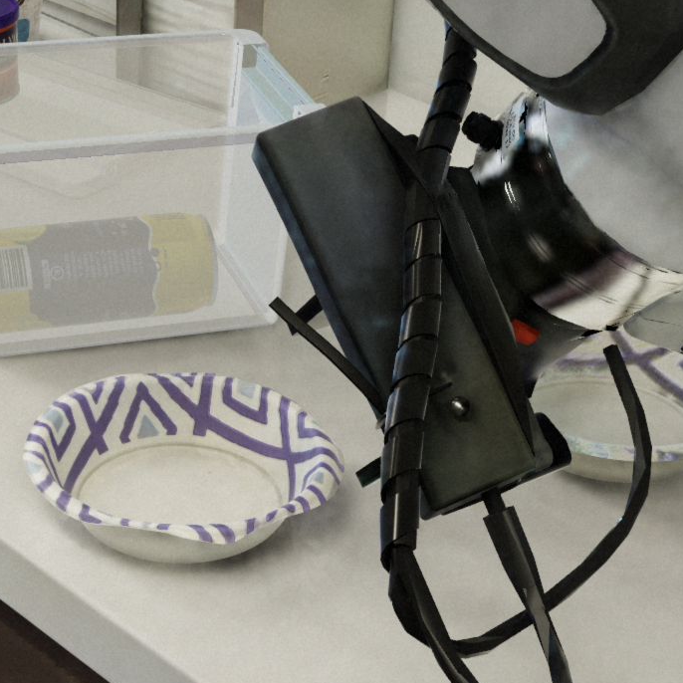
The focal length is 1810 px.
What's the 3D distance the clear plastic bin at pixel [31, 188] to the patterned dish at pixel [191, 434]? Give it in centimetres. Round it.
16 cm

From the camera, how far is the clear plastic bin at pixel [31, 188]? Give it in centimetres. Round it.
95 cm

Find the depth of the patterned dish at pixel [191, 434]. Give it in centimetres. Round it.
92 cm

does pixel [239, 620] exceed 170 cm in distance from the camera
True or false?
false

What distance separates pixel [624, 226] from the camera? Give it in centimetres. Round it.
55 cm

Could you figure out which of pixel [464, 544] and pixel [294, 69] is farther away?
pixel [294, 69]

